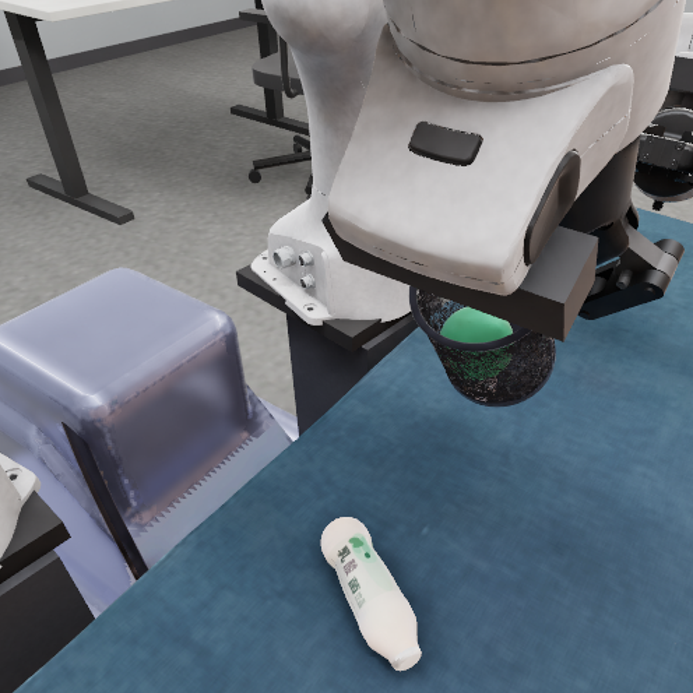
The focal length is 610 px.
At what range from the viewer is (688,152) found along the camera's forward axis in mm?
485

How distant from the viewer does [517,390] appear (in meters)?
0.412

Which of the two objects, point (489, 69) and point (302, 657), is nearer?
point (489, 69)

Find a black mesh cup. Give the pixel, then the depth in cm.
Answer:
(520, 379), 39.8 cm

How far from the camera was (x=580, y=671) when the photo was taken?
0.405 metres

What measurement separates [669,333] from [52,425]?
2.280 feet

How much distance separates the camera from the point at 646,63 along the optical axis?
16.9 centimetres

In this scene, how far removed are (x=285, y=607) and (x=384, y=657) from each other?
8.7 centimetres

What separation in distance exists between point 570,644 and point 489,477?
0.160 metres

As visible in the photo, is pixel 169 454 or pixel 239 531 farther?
pixel 169 454

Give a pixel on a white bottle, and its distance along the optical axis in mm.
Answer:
[363, 569], 434 mm

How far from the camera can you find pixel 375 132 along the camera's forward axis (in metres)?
0.189

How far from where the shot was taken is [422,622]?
43.9 cm

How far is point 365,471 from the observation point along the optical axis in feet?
1.819

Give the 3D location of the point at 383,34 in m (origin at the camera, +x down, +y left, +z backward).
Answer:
(-0.096, -0.012, -0.196)

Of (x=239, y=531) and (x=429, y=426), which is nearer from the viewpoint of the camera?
(x=239, y=531)

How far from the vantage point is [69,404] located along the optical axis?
1.991 ft

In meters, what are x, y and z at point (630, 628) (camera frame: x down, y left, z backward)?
(0.208, -0.210, -0.427)

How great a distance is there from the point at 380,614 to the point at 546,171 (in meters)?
0.335
